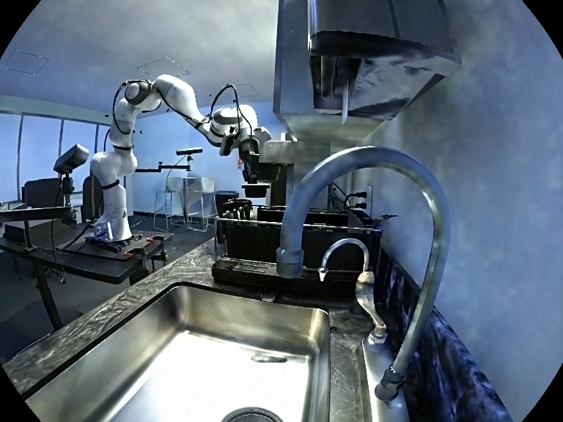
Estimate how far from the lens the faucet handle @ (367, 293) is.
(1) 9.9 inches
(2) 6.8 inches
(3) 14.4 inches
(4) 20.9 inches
3
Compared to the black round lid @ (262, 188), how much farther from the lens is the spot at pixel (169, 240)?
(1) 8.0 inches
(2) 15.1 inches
2
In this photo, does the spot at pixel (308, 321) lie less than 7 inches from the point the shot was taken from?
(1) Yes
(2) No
2
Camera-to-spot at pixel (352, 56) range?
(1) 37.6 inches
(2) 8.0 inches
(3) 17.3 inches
2
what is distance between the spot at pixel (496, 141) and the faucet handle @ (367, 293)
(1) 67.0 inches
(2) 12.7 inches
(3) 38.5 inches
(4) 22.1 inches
2
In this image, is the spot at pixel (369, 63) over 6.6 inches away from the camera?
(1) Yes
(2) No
1
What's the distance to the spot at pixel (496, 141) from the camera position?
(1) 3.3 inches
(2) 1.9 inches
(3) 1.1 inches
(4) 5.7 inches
4
